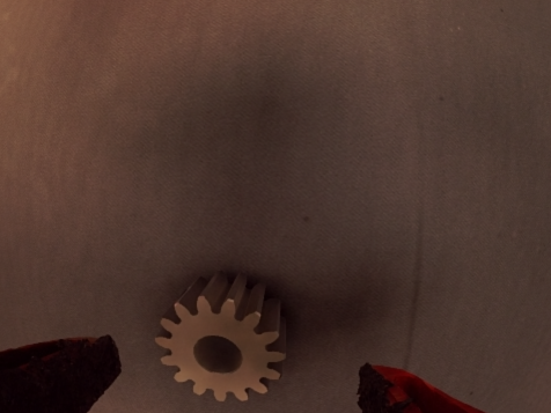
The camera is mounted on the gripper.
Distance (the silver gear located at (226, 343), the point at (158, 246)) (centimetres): 4.5
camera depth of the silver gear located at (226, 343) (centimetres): 10.3
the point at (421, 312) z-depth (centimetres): 10.5
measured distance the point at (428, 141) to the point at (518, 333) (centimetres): 11.6
